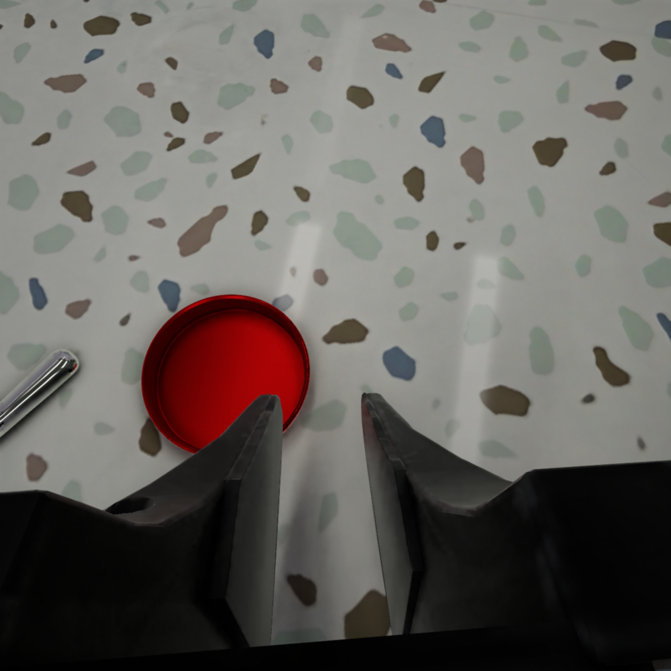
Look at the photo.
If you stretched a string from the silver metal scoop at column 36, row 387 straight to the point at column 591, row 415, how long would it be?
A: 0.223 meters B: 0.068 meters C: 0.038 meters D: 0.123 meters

A

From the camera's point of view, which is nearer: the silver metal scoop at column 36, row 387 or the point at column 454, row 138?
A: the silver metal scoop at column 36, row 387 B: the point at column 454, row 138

A

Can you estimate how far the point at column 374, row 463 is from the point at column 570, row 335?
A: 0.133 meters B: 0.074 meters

A

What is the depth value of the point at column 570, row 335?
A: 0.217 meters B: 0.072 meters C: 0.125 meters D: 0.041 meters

A

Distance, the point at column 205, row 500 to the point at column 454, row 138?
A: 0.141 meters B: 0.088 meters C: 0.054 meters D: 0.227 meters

D

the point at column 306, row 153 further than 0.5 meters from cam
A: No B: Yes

A

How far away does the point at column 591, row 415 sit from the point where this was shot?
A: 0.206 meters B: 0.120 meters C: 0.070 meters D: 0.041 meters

A

